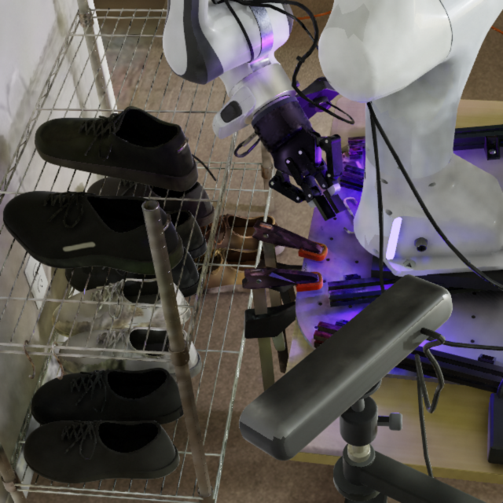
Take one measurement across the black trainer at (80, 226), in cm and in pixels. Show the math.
Real size ≈ 12.9 cm
Opposite edges: (77, 267), (83, 191)
Apparent size = √((83 - 77)² + (267 - 191)²) = 76 px
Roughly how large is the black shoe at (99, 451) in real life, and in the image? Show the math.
Real size ≈ 28.8 cm
Opposite edges: (23, 451), (178, 451)
Apparent size = 178 - 23 = 155 px
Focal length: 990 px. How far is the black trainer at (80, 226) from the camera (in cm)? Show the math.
Depth = focal length × real size / apparent size = 990 × 12.9 / 76 = 168.0 cm
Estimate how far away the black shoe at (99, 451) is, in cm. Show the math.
Depth = focal length × real size / apparent size = 990 × 28.8 / 155 = 183.9 cm
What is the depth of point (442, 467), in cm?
116.4
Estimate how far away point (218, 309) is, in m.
2.302
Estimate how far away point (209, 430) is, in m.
2.077
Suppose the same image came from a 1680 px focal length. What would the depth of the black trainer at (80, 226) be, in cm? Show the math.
Depth = focal length × real size / apparent size = 1680 × 12.9 / 76 = 285.2 cm
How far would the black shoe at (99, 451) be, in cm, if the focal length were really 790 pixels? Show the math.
Depth = focal length × real size / apparent size = 790 × 28.8 / 155 = 146.8 cm
